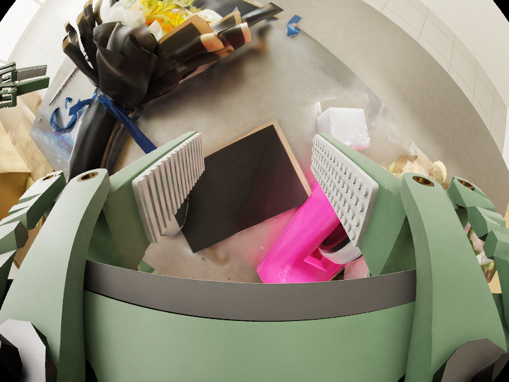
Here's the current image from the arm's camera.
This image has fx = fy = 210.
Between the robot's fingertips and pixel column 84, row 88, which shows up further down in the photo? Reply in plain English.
The robot's fingertips are further down in the photo.
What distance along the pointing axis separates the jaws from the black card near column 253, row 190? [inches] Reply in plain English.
Along the gripper's pointing direction, the black card near column 253, row 190 lies ahead of the fingertips by 5.1 in.
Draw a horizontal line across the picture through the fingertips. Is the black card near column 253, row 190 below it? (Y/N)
Y.
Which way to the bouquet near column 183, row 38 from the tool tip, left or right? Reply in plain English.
The bouquet near column 183, row 38 lies to the gripper's left.
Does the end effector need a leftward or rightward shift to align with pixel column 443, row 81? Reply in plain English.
To reach pixel column 443, row 81, the hand has to go right.
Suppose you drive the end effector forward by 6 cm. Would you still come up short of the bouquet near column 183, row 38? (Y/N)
Y
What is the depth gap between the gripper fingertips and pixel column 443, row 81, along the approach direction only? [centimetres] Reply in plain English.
To be level with pixel column 443, row 81, the gripper must still advance 22.0 cm.
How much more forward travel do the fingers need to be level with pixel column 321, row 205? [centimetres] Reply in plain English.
The along-axis distance from the fingertips to pixel column 321, row 205 works out to 7.7 cm.
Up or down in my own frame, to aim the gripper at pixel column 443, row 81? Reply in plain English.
To aim directly at pixel column 443, row 81, the end effector must shift, in its own frame, up.
